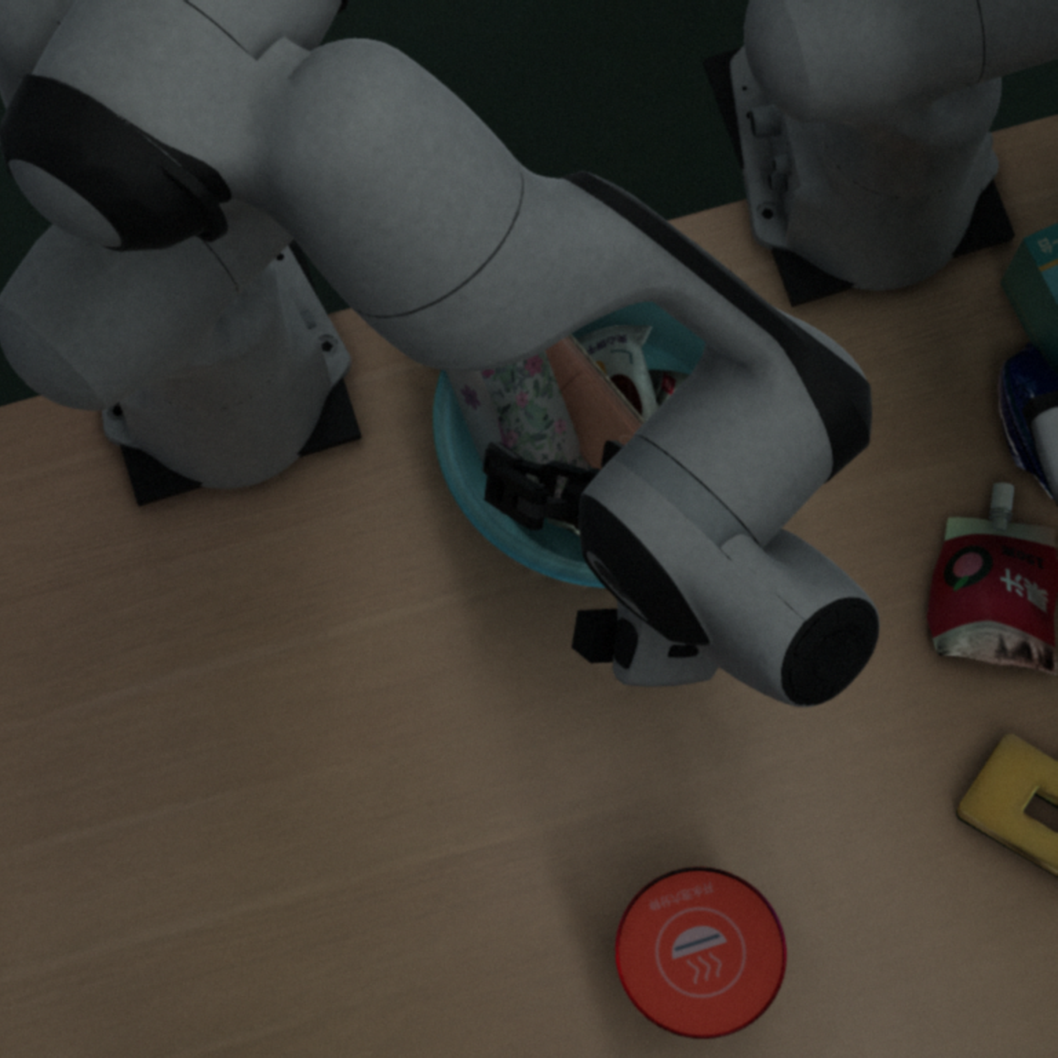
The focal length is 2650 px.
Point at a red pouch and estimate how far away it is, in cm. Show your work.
Position in the image: (982, 597)
Endpoints: (988, 662), (1010, 512)
Apparent span = √((1010 - 988)² + (662 - 512)²) = 152 px
Actual span ≈ 11.1 cm
Distance from the camera = focal length · actual span / apparent span = 2650 · 11.1 / 152 = 193.5 cm
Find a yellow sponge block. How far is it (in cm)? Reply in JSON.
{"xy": [1000, 802], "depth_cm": 181.8}
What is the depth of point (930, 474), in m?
1.907
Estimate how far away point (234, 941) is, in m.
1.851
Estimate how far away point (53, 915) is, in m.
1.863
